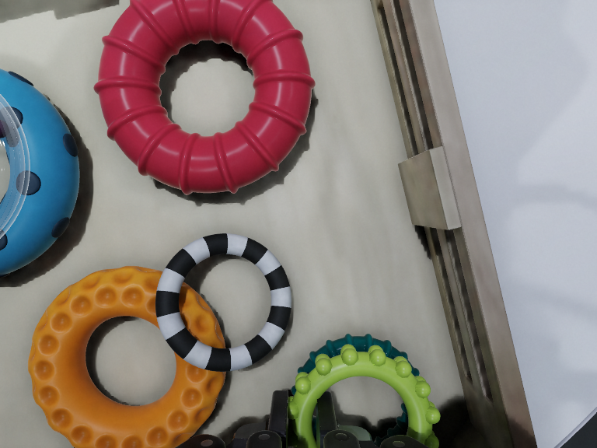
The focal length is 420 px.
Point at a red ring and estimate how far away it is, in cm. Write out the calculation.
Location: (284, 103)
Edges: (98, 97), (310, 97)
Size in pixels = 310 - 98 = 212 px
Physical size ≈ 8.9 cm
Depth = focal length × physical size / size in pixels = 420 × 8.9 / 212 = 17.6 cm
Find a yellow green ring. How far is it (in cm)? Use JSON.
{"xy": [359, 363], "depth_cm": 17.9}
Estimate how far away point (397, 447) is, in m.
0.138
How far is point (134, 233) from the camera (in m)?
0.204
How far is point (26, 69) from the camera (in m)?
0.201
